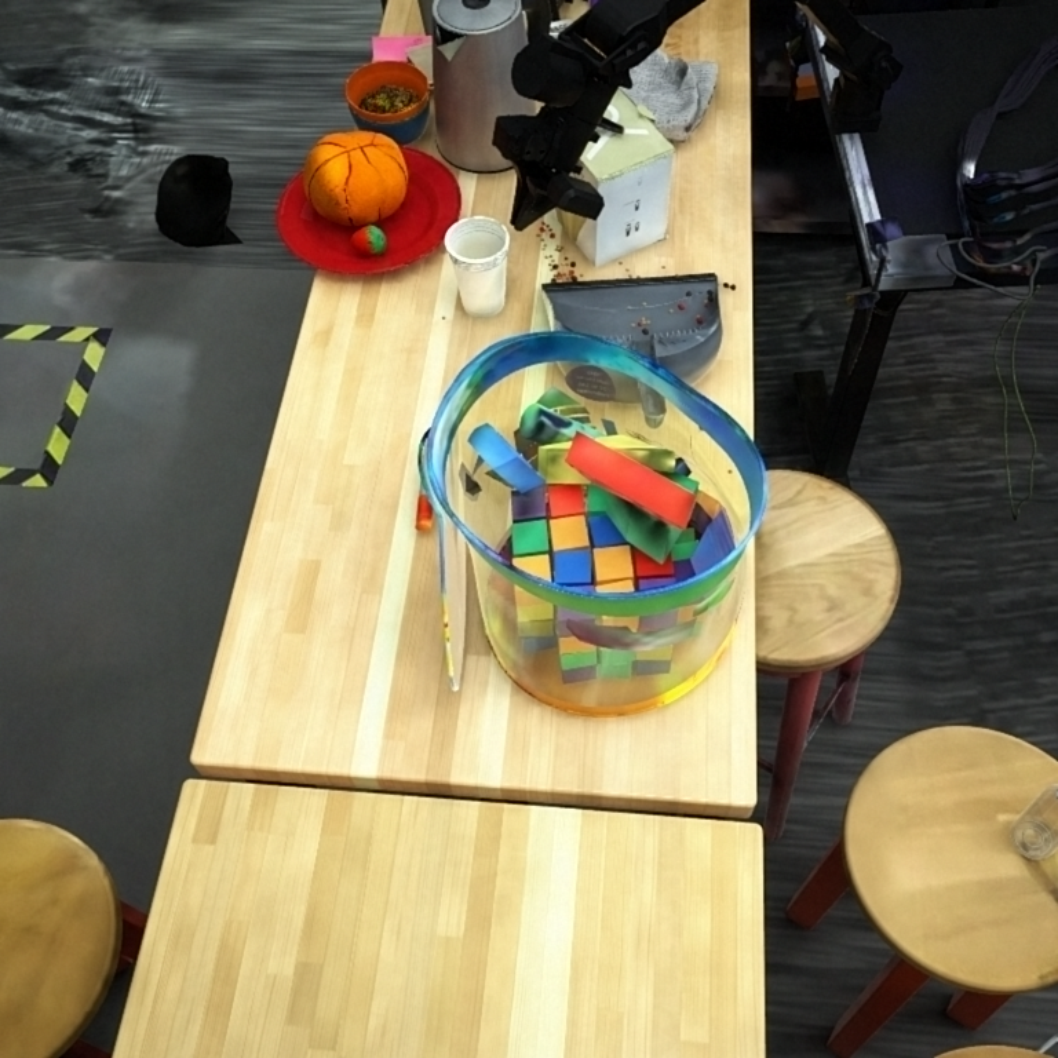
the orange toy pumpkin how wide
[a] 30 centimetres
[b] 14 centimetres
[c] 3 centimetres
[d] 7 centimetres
[b] 14 centimetres
